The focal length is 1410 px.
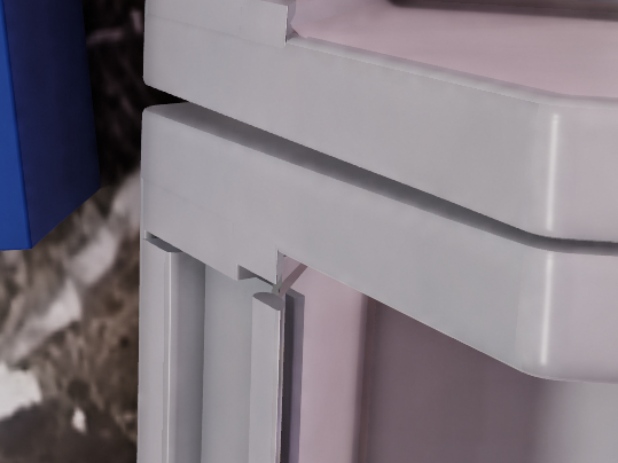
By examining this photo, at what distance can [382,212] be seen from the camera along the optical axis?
0.119 metres

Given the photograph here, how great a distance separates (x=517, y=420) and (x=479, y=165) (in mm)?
87

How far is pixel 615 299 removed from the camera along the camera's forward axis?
4.06 inches

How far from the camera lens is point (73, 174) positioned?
0.176 metres

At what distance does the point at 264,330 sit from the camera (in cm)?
13.9

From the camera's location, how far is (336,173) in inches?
4.96

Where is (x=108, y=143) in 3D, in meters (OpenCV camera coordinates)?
(-0.026, -0.012, 0.187)

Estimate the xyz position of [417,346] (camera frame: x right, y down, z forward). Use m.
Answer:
(0.014, 0.015, 0.187)

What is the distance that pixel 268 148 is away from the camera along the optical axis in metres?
0.136

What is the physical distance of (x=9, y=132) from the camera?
15.5 cm

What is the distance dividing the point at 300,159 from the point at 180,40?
2.4 cm

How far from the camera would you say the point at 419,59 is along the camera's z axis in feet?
0.393

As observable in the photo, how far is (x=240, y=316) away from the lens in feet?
0.495

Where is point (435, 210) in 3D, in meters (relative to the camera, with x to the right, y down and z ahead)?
(0.010, -0.002, 0.114)
